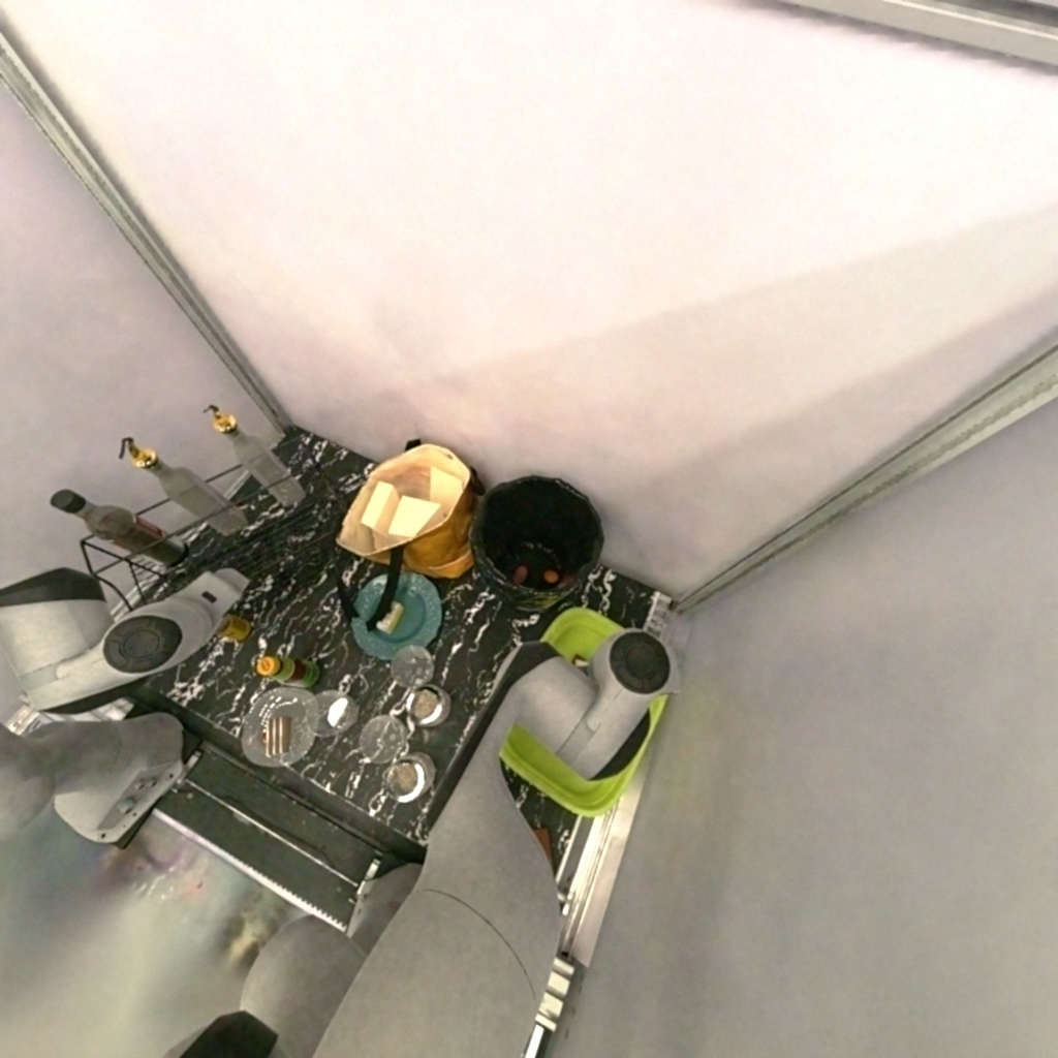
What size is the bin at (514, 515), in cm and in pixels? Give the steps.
Actual size ≈ 26.1 cm
Opposite edges: (479, 574), (589, 501)
Size in pixels = sqrt((589 - 479)^2 + (574 - 501)^2) = 132 px
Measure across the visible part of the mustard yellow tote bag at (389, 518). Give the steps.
Actual size ≈ 27.3 cm
Opposite edges: (362, 487), (439, 577)
Size in pixels = sqrt((439 - 362)^2 + (577 - 487)^2) = 118 px
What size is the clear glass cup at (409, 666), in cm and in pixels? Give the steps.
Actual size ≈ 9.0 cm
Opposite edges: (390, 666), (433, 666)
Size in pixels = 433 - 390 = 43 px
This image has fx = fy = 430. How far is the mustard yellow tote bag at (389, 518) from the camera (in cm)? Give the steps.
Depth = focal length * actual size / size in pixels = 430 * 27.3 / 118 = 99.5 cm
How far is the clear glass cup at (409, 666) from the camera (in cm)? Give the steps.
Depth = focal length * actual size / size in pixels = 430 * 9.0 / 43 = 90.0 cm
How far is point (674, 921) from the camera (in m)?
0.586
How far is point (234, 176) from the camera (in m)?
0.583
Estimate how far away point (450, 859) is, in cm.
30.9
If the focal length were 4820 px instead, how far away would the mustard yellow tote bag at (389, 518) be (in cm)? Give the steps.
Depth = focal length * actual size / size in pixels = 4820 * 27.3 / 118 = 1115.1 cm
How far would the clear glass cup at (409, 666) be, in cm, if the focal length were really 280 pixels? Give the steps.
Depth = focal length * actual size / size in pixels = 280 * 9.0 / 43 = 58.6 cm
